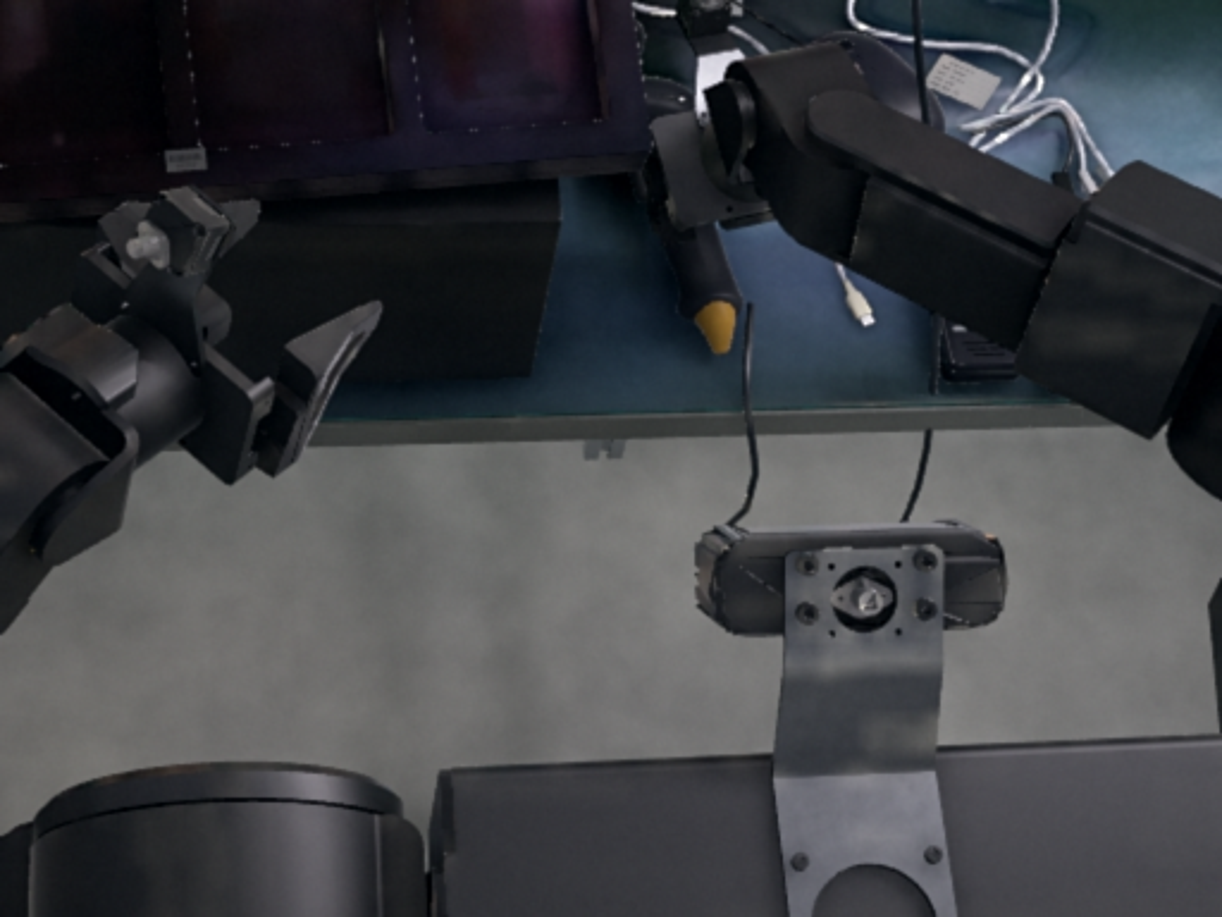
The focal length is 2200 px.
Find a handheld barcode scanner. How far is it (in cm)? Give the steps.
Pixel: (707, 292)
Opposite edges: (678, 301), (734, 280)
Size in pixels = √((734 − 678)² + (301 − 280)²) = 60 px
Actual size ≈ 3.8 cm
Depth = focal length × actual size ÷ size in pixels = 2200 × 3.8 ÷ 60 = 139.3 cm
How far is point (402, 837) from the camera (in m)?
0.695
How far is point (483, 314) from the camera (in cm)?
127.8
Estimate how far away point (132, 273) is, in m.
0.924
